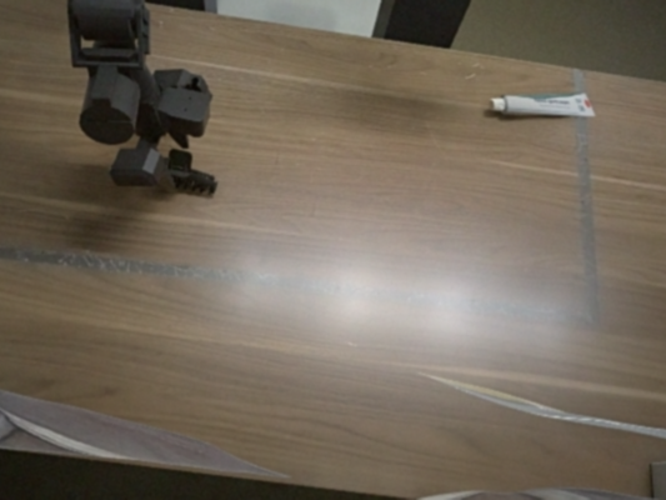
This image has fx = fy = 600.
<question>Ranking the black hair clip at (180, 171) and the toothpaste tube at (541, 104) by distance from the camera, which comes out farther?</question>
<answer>The toothpaste tube</answer>
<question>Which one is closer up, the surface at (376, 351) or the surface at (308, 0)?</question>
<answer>The surface at (376, 351)</answer>
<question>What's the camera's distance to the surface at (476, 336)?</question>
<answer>856mm</answer>
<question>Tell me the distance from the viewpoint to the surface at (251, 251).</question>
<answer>860mm</answer>
